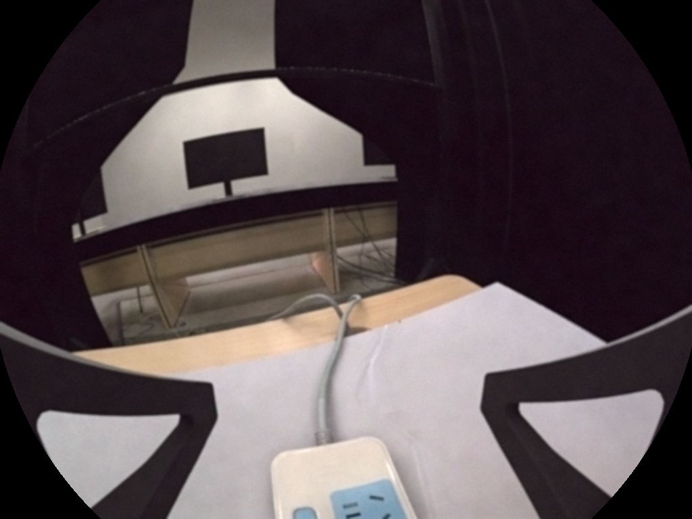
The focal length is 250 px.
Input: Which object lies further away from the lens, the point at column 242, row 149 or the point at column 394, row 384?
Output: the point at column 242, row 149
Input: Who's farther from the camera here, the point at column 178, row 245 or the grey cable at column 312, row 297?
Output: the point at column 178, row 245
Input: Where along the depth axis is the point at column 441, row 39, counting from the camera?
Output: 80.8 centimetres
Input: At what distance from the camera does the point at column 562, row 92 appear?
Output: 52.1 centimetres
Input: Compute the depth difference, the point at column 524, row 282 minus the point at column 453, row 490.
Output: 88.2 centimetres
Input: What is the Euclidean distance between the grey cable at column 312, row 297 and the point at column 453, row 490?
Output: 26.3 centimetres
